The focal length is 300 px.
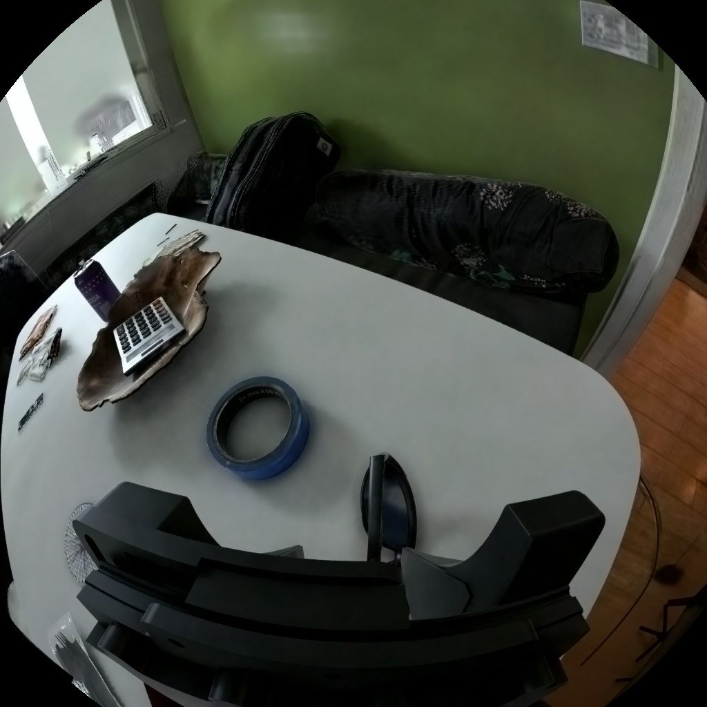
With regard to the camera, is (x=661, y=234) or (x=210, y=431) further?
(x=661, y=234)

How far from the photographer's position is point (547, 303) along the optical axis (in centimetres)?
59.1

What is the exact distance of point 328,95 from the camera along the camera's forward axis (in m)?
0.765

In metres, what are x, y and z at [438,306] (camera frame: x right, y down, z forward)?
(0.099, -0.054, 0.333)

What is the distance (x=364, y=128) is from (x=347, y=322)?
2.783ft

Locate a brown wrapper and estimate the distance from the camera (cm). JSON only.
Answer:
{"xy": [25, 351], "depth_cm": 48.7}

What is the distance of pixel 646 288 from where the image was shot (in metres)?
0.477

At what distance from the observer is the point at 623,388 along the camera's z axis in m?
0.915

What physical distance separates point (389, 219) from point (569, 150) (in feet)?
1.695

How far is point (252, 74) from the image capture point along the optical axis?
83.8cm

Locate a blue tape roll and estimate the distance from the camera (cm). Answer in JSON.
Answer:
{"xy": [273, 385], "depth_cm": 26.8}

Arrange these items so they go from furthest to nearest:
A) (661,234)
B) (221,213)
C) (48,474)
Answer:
1. (221,213)
2. (661,234)
3. (48,474)

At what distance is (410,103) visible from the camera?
2.099ft

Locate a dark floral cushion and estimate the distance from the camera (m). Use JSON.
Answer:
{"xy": [570, 231], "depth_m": 0.451}

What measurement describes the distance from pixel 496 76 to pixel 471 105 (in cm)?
11.3

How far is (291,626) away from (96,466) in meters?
0.407

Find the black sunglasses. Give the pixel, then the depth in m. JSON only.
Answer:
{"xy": [398, 533], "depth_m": 0.191}

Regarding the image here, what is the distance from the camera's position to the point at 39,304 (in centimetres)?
90.3

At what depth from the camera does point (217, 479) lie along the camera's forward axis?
0.786ft

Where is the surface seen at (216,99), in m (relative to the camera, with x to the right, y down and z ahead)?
(-0.736, -1.363, 1.074)

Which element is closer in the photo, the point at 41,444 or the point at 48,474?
the point at 48,474

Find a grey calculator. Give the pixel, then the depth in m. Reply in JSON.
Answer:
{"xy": [145, 331], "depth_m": 0.346}

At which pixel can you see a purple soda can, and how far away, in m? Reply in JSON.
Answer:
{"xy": [98, 288], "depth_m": 0.399}
